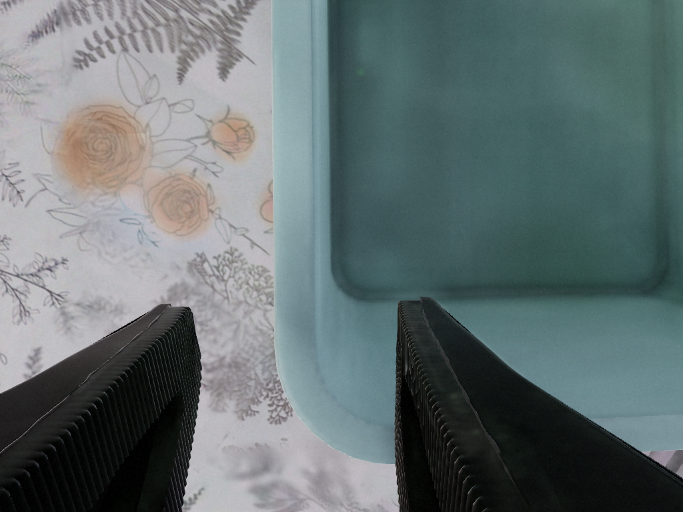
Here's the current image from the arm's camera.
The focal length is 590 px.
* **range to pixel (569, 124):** 28.3 centimetres.
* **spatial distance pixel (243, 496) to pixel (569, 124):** 23.2 centimetres.
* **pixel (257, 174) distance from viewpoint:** 27.1 centimetres.
